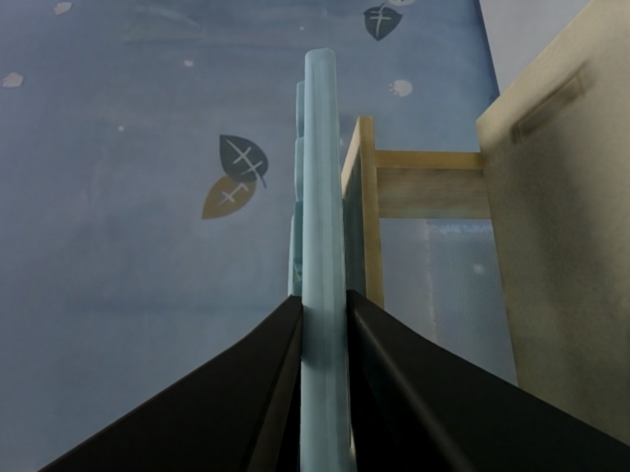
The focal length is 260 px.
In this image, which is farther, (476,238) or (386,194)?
(476,238)

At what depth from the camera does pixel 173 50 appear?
1.001 ft

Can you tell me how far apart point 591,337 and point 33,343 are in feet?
1.111

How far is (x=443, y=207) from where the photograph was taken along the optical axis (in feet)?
0.596

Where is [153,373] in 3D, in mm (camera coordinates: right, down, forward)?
(-129, 110, 210)

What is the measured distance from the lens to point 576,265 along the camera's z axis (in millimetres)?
84

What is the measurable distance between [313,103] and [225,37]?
33.9 centimetres

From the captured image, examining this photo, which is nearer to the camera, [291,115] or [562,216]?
[562,216]

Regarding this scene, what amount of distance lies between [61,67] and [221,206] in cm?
25.7

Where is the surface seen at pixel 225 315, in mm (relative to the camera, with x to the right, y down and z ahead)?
(-77, 68, 225)

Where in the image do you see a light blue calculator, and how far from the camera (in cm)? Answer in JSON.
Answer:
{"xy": [326, 292], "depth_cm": 5.4}

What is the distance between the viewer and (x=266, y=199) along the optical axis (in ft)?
0.793

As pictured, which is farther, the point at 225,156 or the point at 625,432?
the point at 225,156

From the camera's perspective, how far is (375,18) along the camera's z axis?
327 mm

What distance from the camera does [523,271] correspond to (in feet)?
0.342

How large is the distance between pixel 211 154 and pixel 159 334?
170 millimetres

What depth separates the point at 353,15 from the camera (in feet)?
1.086

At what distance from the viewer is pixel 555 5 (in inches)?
8.40
